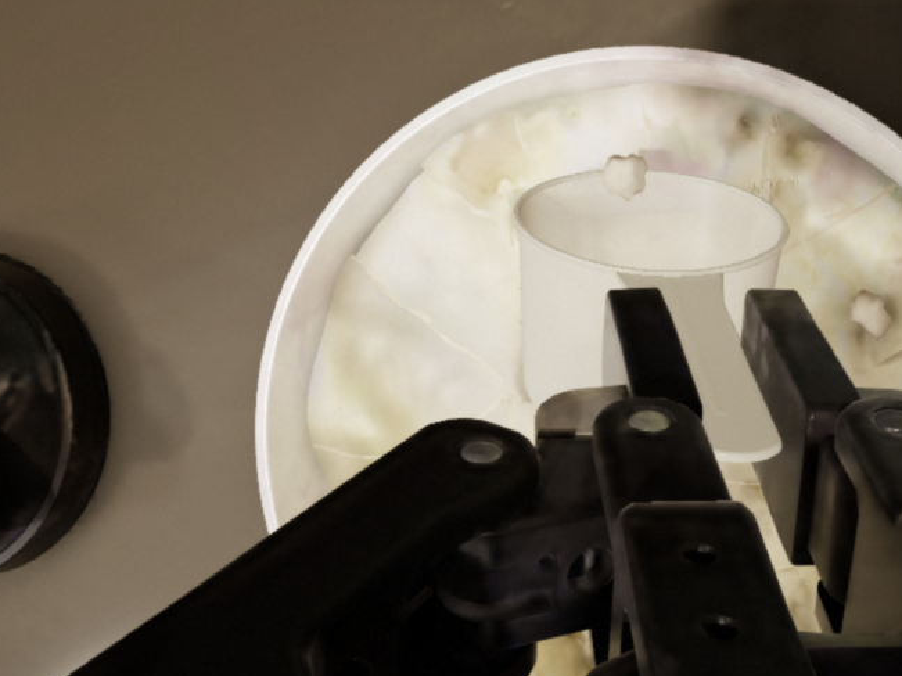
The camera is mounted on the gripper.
Q1. am I lined up on the powder at pixel (471, 259) to within 0.02 meters
Answer yes or no.
A1. No

Q2. Is the white bowl at pixel (340, 223) within a radius of 0.09 meters around the gripper fingertips? Answer yes or no.
A2. No

Q3. The powder at pixel (471, 259): how far in front of the fingers, along the direction the hand points?
A3. 0.101 meters

